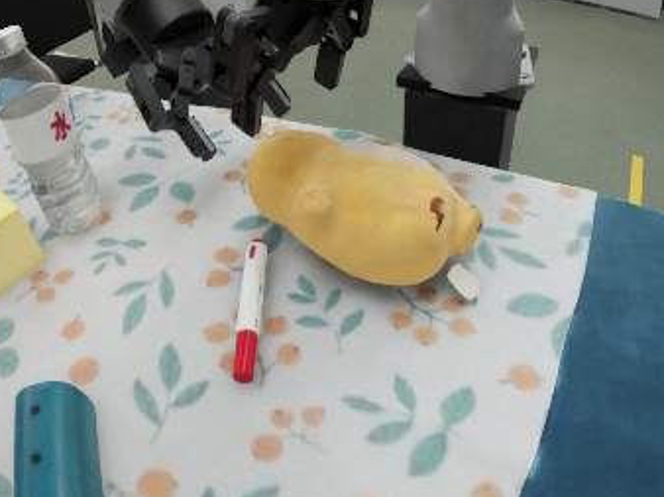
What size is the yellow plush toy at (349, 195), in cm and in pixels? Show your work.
Real size ~ 17.9 cm
Endpoints: (261, 142), (449, 255)
Size in pixels = sqrt((449 - 261)**2 + (255 - 142)**2) = 219 px
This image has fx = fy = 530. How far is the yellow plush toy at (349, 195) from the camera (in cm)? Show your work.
Depth = focal length * real size / size in pixels = 530 * 17.9 / 219 = 43.3 cm
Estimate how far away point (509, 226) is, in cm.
46.0
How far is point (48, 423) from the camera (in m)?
0.303
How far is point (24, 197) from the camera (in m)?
0.584
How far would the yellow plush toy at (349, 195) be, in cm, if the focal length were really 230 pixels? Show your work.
Depth = focal length * real size / size in pixels = 230 * 17.9 / 219 = 18.8 cm
